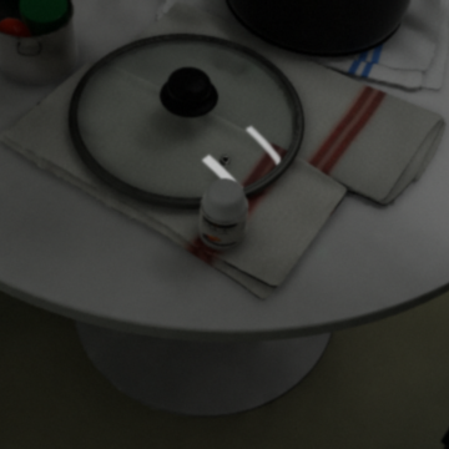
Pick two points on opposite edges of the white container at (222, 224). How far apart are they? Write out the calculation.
Physical span ≈ 4.3 cm
Opposite edges: (199, 223), (246, 226)
Span in the image = sqrt((246 - 199)^2 + (226 - 223)^2) = 47 px
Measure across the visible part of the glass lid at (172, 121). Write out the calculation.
Physical span ≈ 24.4 cm
Opposite edges: (68, 121), (304, 121)
Span in the image = 304 - 68 = 236 px
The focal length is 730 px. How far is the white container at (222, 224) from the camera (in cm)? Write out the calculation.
Depth = focal length * physical span / span in the image = 730 * 4.3 / 47 = 66.8 cm
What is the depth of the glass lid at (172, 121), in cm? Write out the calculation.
Depth = focal length * physical span / span in the image = 730 * 24.4 / 236 = 75.5 cm
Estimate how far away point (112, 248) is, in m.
0.68
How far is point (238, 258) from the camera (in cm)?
68.7
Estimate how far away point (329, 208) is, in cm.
73.4
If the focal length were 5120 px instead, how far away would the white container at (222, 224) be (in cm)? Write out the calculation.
Depth = focal length * physical span / span in the image = 5120 * 4.3 / 47 = 468.4 cm
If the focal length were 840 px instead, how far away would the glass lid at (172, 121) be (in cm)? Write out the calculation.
Depth = focal length * physical span / span in the image = 840 * 24.4 / 236 = 86.8 cm
